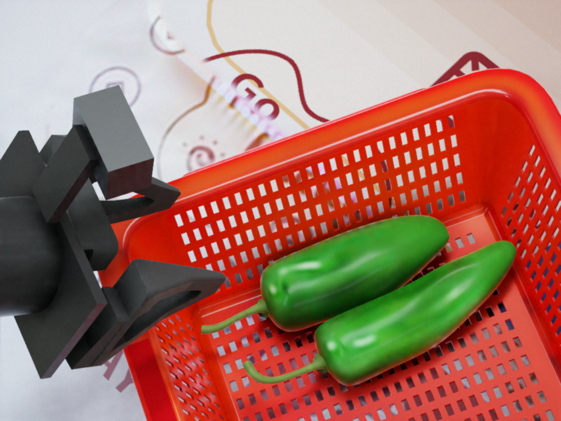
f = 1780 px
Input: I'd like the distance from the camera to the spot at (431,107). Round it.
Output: 98 cm
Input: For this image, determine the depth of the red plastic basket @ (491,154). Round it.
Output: 101 cm
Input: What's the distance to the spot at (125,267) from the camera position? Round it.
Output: 95 cm
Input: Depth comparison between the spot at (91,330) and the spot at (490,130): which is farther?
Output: the spot at (490,130)
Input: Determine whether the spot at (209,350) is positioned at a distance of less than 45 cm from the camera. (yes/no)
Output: no
